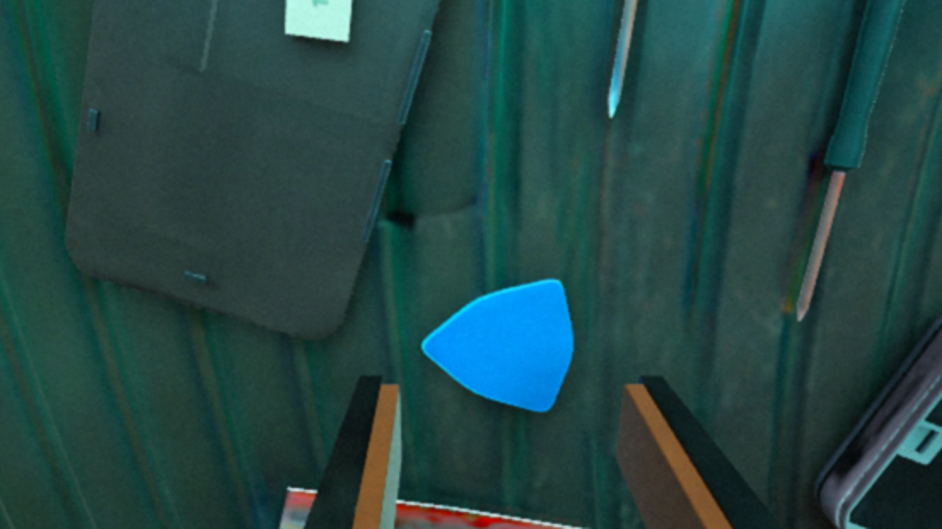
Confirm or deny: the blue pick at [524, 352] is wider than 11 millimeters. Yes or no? yes
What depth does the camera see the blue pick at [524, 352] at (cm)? Looks like 11.7 centimeters.
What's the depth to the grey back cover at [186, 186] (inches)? Approximately 4.2 inches.
